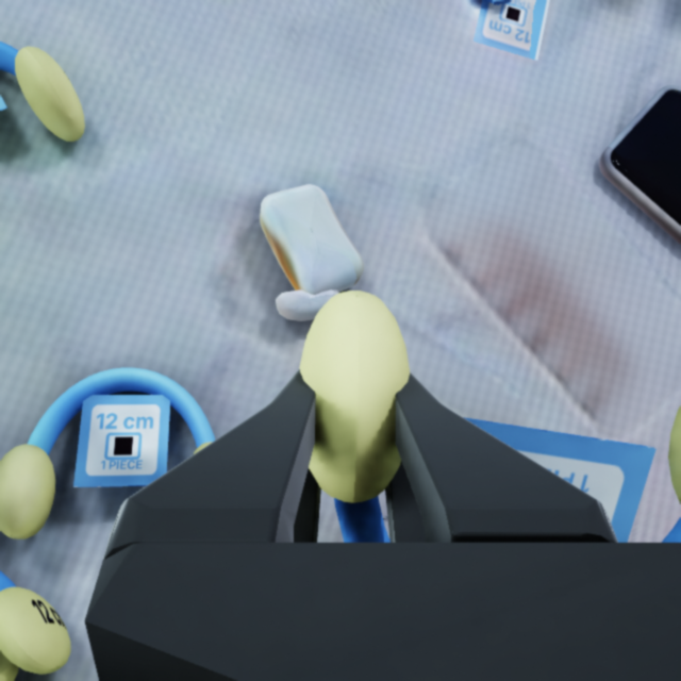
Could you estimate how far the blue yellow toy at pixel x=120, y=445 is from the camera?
360 mm.
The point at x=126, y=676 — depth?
81 mm.
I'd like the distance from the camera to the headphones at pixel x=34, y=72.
363 mm.
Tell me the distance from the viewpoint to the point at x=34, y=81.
365 mm.
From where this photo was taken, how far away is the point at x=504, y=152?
445 mm.
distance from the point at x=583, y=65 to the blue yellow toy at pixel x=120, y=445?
353 mm.
